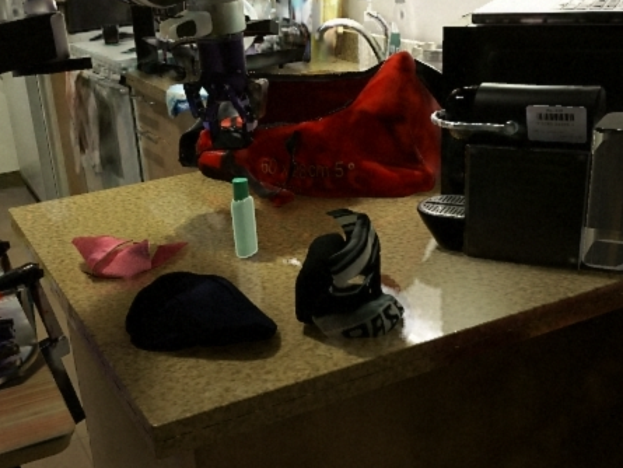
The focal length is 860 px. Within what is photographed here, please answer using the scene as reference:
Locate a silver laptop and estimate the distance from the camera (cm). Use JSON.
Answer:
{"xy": [507, 9], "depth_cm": 125.1}

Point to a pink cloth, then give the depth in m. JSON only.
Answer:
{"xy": [95, 252], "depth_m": 1.230}

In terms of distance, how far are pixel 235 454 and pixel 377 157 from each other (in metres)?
0.561

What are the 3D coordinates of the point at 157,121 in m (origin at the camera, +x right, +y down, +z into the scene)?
(-0.497, -0.363, 2.779)

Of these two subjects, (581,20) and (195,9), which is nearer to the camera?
(581,20)

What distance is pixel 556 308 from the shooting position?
1077mm

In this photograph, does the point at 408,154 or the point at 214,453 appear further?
the point at 408,154

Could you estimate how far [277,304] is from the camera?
1.107 meters

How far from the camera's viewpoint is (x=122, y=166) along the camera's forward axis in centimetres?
310.3

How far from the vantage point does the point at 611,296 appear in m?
1.119

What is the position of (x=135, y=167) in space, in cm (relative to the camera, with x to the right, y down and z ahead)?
(-62.2, -23.4, 302.5)

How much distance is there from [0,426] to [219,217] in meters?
0.625

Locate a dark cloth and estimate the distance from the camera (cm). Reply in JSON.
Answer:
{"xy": [181, 321], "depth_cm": 98.5}

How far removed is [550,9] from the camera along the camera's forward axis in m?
1.214

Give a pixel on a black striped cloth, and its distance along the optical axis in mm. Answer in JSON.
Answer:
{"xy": [335, 301], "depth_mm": 988}

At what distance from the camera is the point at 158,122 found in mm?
2769

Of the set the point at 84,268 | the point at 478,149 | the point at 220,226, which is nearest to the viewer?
the point at 478,149

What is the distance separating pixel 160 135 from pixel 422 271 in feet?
5.788

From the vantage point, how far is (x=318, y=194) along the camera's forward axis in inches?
58.98

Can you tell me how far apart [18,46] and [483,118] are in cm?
75.4

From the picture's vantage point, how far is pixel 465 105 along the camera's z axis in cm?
116.4

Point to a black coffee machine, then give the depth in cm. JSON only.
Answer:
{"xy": [564, 178], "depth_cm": 111.3}
